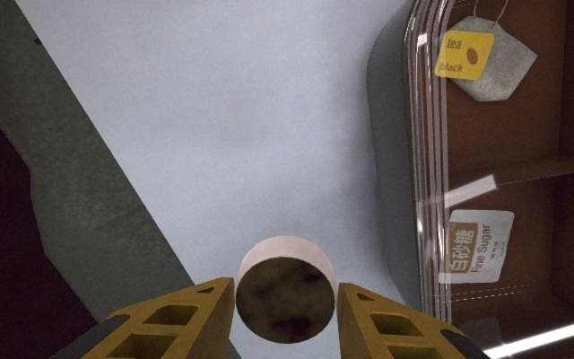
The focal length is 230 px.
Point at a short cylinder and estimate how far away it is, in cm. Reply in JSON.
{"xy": [282, 284], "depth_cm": 7.5}
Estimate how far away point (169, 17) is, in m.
0.167
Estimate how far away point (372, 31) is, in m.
0.164
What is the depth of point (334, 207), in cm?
19.5
